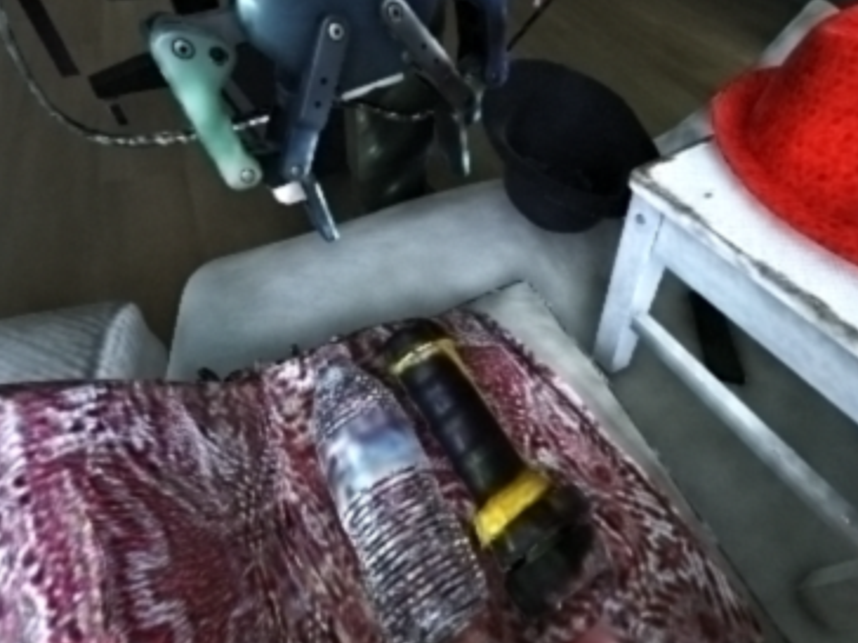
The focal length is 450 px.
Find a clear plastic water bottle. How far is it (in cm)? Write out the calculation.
Pixel: (397, 500)
Opposite edges: (340, 358), (447, 642)
Span in pixels = sqrt((447 - 340)^2 + (642 - 358)^2) = 303 px
Actual span: about 17.9 cm
Distance from the camera = focal length * actual span / span in pixels = 450 * 17.9 / 303 = 26.6 cm
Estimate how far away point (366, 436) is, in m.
0.277
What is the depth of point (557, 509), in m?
0.281
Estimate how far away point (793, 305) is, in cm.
25.1
